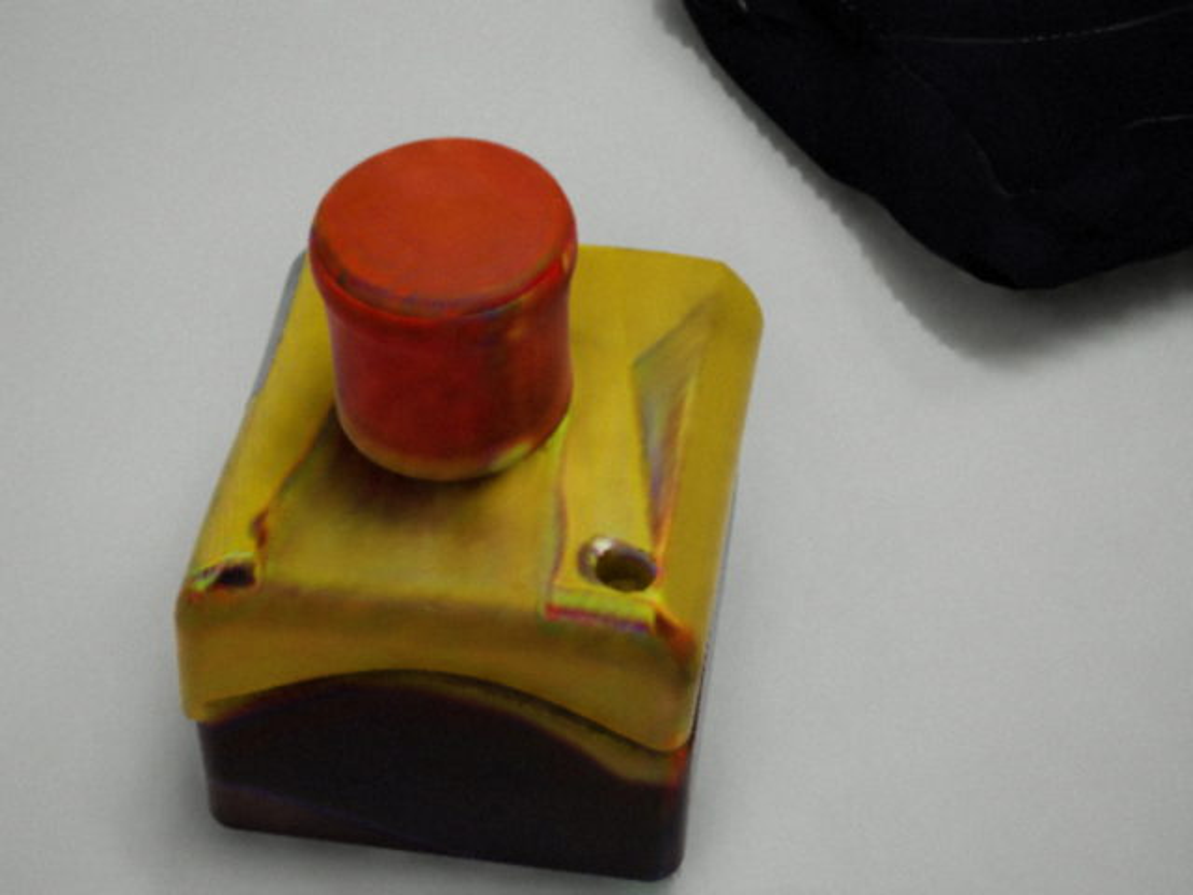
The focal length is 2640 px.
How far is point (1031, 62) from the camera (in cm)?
49.1
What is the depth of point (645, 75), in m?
0.523
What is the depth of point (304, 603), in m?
0.374
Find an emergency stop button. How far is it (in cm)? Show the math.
Location: (444, 584)
Edge pixels: (223, 464), (730, 540)
Size in the image = √((730 - 223)² + (540 - 464)²) = 513 px
Actual size ≈ 7.6 cm
Distance from the camera = focal length · actual size / size in the image = 2640 · 7.6 / 513 = 39.1 cm
